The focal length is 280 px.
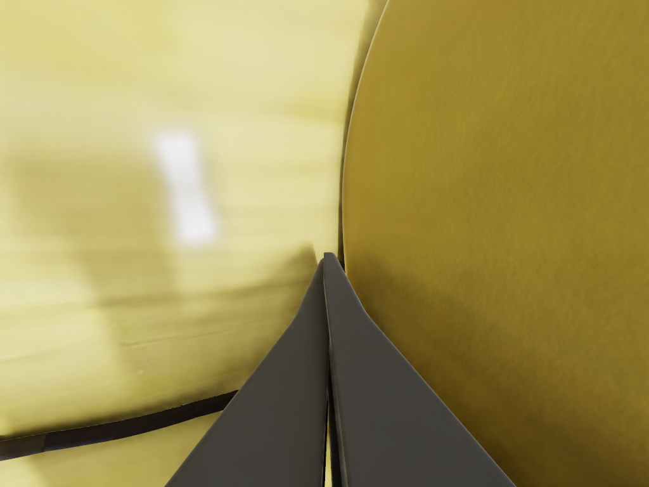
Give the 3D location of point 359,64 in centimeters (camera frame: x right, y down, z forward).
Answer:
(1.2, -6.4, 9.9)

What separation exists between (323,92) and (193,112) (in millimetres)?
43

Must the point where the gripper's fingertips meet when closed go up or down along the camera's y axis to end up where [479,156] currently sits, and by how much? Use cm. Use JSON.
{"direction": "up", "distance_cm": 2.5}

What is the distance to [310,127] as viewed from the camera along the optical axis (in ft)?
0.313

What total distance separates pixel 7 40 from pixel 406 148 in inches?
3.78

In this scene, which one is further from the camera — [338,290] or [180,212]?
[180,212]

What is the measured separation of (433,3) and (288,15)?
1.78 inches

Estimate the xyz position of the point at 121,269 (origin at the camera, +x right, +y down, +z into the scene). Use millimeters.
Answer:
(-58, 8, 79)

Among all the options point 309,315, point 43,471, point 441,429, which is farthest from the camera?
point 43,471

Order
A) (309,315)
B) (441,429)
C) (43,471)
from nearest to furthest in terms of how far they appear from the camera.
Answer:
1. (441,429)
2. (309,315)
3. (43,471)

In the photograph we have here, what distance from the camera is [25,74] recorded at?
2.54 inches

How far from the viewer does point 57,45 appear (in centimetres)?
6.6

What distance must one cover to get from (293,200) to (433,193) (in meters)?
0.049

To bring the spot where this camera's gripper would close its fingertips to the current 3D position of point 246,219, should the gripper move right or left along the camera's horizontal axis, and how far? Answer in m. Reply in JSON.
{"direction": "left", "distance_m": 0.027}

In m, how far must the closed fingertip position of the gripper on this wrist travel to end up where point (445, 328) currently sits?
0.041

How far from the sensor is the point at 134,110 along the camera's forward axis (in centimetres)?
7.4

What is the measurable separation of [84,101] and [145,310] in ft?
0.190

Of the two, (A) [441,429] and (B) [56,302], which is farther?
(B) [56,302]

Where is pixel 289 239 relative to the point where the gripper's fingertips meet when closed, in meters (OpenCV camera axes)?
(-0.013, -0.010, 0.008)

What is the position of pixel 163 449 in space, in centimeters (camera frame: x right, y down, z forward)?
(-5.4, 6.8, 9.1)

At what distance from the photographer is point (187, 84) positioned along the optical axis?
0.078 meters

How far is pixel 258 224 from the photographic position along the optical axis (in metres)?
0.093

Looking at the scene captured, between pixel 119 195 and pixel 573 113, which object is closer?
pixel 573 113

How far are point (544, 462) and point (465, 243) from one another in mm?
38

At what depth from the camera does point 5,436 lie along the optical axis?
0.073 metres

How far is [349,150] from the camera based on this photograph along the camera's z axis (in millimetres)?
96

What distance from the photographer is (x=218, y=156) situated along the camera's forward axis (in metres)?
0.085
